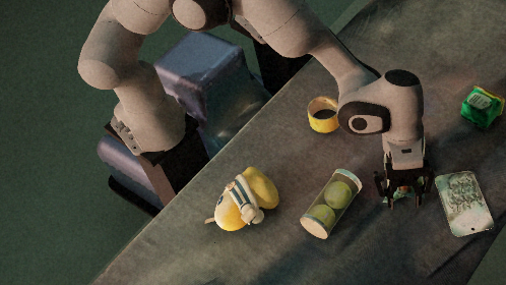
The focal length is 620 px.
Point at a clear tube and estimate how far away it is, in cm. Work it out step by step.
Pixel: (341, 194)
Opposite edges: (322, 189), (347, 207)
Size in the image = sqrt((347 - 322)**2 + (207 - 189)**2) = 31 px
True size ~ 7.0 cm
Depth = focal length * true size / size in the image = 620 * 7.0 / 31 = 140.0 cm
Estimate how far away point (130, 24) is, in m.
1.277
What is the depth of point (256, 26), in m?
1.178
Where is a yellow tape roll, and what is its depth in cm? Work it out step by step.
Pixel: (316, 105)
Opposite edges: (322, 95), (324, 132)
Size in the image = sqrt((324 - 322)**2 + (132 - 95)**2) = 37 px
True size ~ 9.9 cm
Depth = focal length * true size / size in the image = 620 * 9.9 / 37 = 165.9 cm
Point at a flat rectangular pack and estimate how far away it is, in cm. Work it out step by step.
Pixel: (464, 192)
Opposite edges: (444, 209), (482, 196)
Size in the image = sqrt((482 - 444)**2 + (209 - 196)**2) = 40 px
True size ~ 9.7 cm
Depth = focal length * true size / size in the image = 620 * 9.7 / 40 = 150.3 cm
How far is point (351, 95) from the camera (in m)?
1.277
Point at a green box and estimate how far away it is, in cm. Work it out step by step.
Pixel: (488, 110)
Opposite edges: (465, 99), (495, 116)
Size in the image = sqrt((495 - 465)**2 + (116 - 99)**2) = 34 px
True size ~ 8.9 cm
Depth = focal length * true size / size in the image = 620 * 8.9 / 34 = 162.3 cm
